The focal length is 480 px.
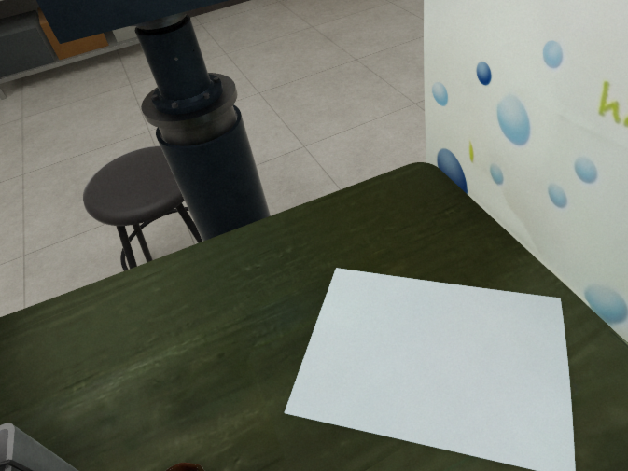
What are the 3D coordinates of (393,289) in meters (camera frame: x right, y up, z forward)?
(0.107, -0.071, 0.636)

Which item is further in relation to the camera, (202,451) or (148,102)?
(148,102)

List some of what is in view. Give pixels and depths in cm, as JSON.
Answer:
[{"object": "stool", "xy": [137, 173], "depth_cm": 139.2}, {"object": "white blank paper sheet", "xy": [455, 371], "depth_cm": 54.5}]

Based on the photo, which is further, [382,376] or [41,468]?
[382,376]

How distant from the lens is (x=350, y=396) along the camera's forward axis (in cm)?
54.6

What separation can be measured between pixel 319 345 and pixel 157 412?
199 mm

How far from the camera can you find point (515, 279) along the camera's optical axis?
2.029ft

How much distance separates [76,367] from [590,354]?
620mm

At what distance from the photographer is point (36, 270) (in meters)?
1.86

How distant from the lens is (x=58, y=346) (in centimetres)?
66.1

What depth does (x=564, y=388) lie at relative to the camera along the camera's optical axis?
512mm

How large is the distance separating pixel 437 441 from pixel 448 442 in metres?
0.01

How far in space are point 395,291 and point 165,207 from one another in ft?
2.78

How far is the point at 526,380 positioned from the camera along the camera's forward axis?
1.722ft

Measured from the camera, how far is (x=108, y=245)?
6.222 ft

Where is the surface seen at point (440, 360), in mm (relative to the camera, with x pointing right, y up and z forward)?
(149, -145, 557)

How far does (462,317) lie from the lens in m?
0.59

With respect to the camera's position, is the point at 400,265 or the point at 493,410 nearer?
the point at 493,410
